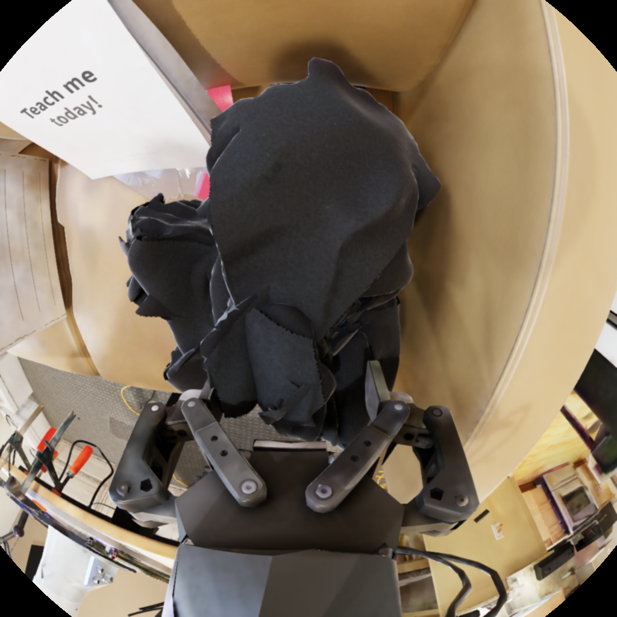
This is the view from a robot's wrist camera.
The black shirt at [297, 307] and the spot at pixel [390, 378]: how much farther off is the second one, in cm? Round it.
11

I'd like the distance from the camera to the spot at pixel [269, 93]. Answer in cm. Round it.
13

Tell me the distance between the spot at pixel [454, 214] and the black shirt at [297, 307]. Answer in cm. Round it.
15

